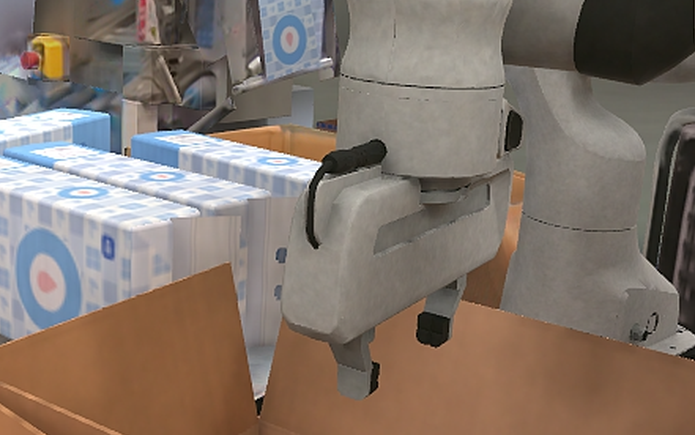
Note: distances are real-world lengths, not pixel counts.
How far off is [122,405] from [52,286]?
0.774ft

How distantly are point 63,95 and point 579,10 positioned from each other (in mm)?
1672

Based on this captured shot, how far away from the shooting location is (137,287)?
31.38 inches

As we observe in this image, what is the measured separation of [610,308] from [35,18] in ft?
5.569

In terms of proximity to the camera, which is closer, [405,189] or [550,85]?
[405,189]

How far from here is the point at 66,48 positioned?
1.930 metres

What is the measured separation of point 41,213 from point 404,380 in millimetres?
375

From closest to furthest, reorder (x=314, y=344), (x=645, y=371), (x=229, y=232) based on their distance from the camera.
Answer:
(x=645, y=371) < (x=314, y=344) < (x=229, y=232)

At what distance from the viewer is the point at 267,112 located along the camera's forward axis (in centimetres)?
206.8

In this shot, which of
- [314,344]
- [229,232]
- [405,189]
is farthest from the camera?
[229,232]

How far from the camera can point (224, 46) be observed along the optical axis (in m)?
1.687

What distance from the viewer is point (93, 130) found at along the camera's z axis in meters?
1.294

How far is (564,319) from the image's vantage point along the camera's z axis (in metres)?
0.881

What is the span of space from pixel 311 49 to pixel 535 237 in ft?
3.054

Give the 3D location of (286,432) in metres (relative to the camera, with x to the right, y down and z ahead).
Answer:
(-0.052, 0.181, 0.778)

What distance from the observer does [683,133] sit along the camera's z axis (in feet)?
4.603

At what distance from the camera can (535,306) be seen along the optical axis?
89.5cm

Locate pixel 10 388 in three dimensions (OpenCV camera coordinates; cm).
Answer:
(-18.9, 9.6, 50.9)

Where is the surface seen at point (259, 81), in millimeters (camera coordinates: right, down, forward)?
(-165, -255, 1695)

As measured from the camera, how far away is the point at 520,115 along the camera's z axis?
1.781 feet

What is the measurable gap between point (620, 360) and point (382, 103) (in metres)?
0.305

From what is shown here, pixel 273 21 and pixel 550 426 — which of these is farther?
pixel 273 21

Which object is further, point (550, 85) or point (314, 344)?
point (550, 85)
